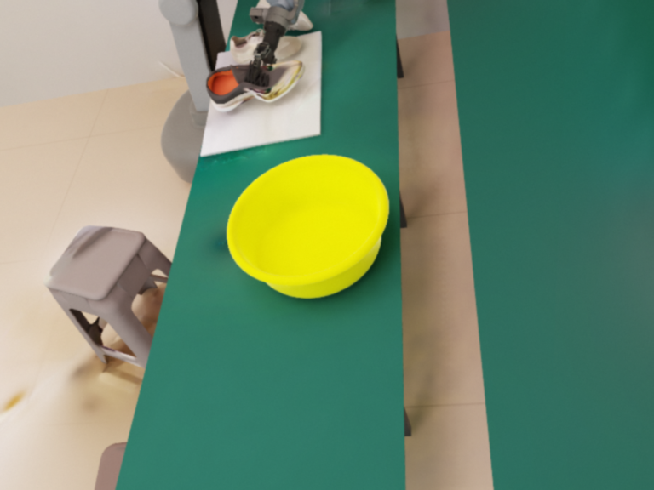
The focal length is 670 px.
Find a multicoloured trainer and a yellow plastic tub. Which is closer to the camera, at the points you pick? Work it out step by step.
Multicoloured trainer: at (223, 84), depth ≈ 207.9 cm
Yellow plastic tub: at (302, 213), depth ≈ 179.6 cm
Compare the depths: 179.6 < 207.9
Closer: yellow plastic tub
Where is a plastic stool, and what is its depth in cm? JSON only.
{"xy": [117, 262], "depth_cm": 217.9}
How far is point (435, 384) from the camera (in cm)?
220.5
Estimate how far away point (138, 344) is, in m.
2.287
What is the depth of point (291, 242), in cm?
174.0
